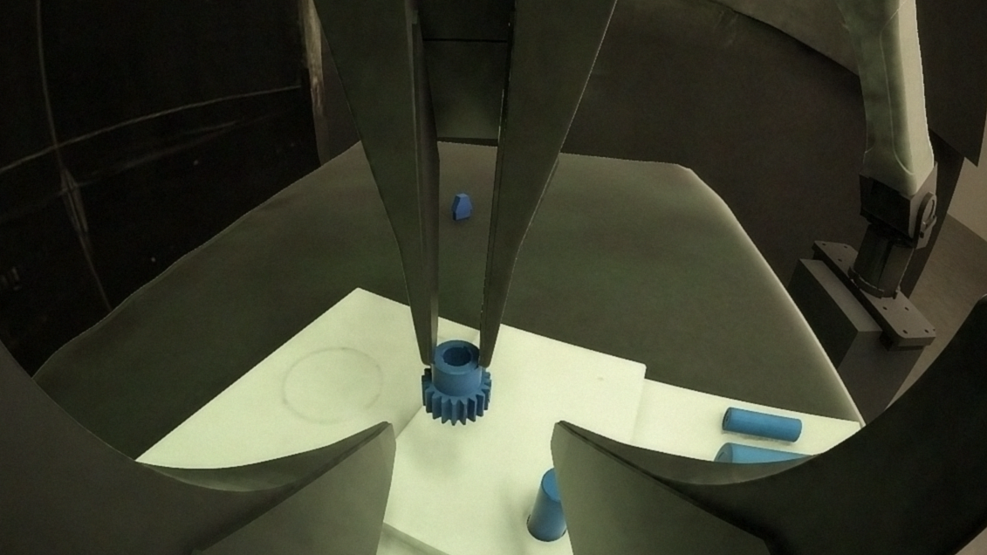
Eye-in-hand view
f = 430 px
Prompt: Vertically, in the gripper's view, how far is the small blue gear at pixel (458,360) from the jaws' center line in millimeters?
Response: 8 mm up

Prompt: Up or down, in the image from the gripper's camera, to point the fingers at the thin blue cylinder at pixel (739,417)?
Response: Down

Prompt: Is it a move to the right to line the TCP up with the thin blue cylinder at pixel (739,417)? Return a boolean.
Response: True

Prompt: In the tool frame, what's the up-or-down component of the offset to point (866,102) from the tool axis in millimeters?
Response: 91 mm up

Prompt: How far must you still advance to be level with the small blue gear at pixel (458,360) in millimeters?
Response: ~24 mm

Prompt: What's the along-axis gap between the gripper tips and the thin blue cylinder at pixel (739,417) in millimeters?
Response: ~49 mm

